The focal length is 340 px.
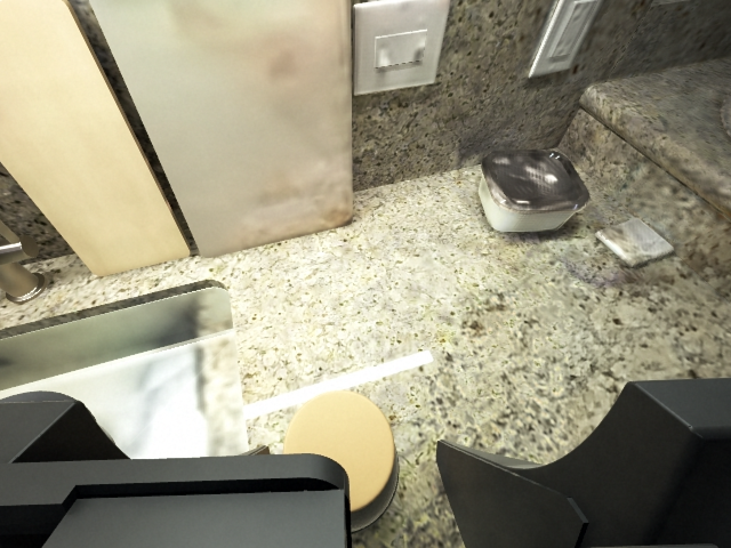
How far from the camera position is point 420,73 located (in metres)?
0.453

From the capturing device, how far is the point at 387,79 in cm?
44.3

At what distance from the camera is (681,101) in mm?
558

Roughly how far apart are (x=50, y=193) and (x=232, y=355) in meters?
0.332

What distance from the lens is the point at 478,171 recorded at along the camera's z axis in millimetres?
630

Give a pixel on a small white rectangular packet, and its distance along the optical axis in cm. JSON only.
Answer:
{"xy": [636, 242], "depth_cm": 52.6}

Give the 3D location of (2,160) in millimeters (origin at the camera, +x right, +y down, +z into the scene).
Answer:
(-387, -121, 336)

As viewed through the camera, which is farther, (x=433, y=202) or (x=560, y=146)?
(x=560, y=146)

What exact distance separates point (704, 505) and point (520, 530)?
0.047 meters

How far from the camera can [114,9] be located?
284 mm

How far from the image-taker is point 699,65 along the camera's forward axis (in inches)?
24.74

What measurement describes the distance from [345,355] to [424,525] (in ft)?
0.606

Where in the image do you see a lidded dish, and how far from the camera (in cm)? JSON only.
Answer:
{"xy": [527, 202], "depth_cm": 48.6}

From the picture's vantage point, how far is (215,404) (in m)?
0.516

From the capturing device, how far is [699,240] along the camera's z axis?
499 millimetres

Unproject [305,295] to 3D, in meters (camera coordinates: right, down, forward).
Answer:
(-0.085, 0.029, 0.466)

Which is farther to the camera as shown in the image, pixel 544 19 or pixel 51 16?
pixel 544 19

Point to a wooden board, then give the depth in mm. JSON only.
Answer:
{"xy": [75, 177], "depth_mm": 371}

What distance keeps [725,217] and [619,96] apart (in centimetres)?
23.7

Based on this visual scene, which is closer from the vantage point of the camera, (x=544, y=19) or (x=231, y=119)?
(x=231, y=119)
